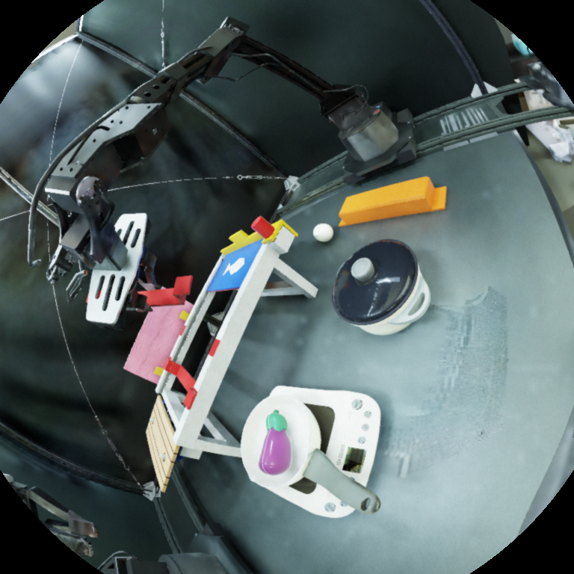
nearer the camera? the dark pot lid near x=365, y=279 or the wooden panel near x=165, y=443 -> the dark pot lid
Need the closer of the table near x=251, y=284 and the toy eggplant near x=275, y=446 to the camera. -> the toy eggplant
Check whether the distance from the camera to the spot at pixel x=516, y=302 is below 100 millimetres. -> no
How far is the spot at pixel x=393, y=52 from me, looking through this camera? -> 322 millimetres
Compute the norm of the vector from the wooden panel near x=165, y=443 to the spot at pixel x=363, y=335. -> 361 millimetres
